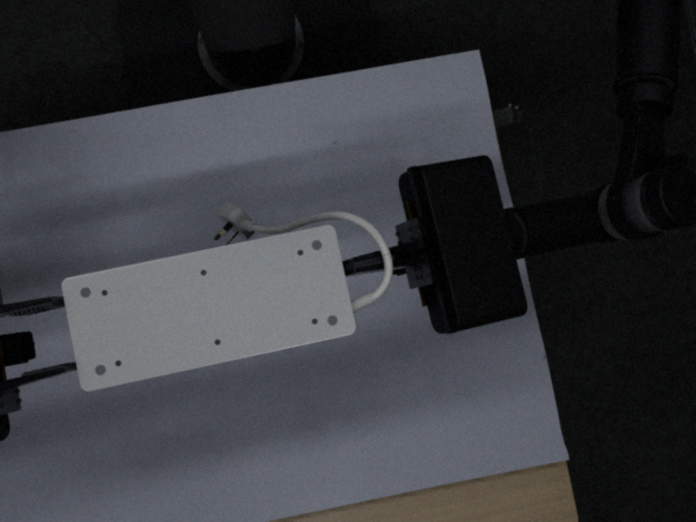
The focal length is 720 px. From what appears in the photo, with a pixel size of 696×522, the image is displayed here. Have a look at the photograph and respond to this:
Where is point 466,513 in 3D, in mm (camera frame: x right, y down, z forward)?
(139, 296, 848)

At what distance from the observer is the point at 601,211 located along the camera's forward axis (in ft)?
2.26

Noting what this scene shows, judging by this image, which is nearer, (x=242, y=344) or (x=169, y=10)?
(x=242, y=344)

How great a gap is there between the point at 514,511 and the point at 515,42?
104.7 centimetres

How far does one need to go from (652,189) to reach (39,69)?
4.192ft

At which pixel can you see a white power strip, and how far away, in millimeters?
[227,288], 573 millimeters

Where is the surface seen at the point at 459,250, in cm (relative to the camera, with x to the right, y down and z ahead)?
(9.4, -0.9, 61.0)

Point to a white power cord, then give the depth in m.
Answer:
[244, 222], 0.724 m

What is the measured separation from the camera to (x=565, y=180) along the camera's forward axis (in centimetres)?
153.1

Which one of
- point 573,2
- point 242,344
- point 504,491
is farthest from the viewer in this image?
point 573,2

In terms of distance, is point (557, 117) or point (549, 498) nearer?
point (549, 498)

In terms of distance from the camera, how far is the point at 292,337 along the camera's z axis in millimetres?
574

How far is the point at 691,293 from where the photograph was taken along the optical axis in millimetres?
1528

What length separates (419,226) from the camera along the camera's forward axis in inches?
23.66

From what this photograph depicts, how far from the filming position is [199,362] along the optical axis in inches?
22.36

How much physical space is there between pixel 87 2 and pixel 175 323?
46.12 inches

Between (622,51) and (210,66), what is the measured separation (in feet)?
3.07

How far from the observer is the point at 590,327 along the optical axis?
1.51 metres

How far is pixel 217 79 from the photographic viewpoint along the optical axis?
4.743 ft
